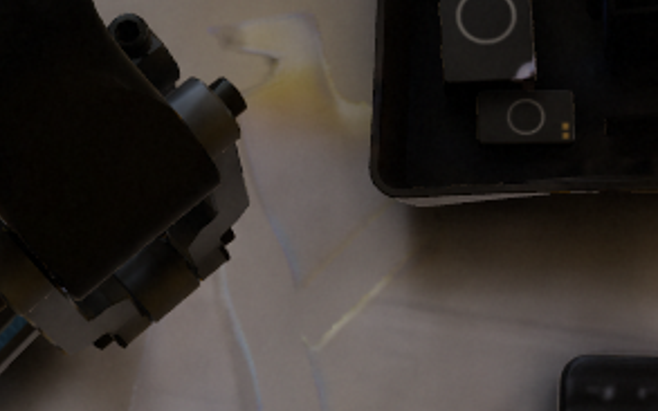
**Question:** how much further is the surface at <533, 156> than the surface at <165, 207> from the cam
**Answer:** That's about 17.6 cm.

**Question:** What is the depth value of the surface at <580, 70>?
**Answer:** It's 34.9 cm away.

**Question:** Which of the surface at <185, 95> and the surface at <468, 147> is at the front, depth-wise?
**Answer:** The surface at <185, 95>, it seems.

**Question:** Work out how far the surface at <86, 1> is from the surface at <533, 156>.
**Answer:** ~20.4 cm

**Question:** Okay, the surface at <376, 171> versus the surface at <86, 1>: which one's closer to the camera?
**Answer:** Pretty sure it's the surface at <86, 1>.

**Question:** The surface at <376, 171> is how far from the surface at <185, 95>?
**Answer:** Approximately 15.8 cm.

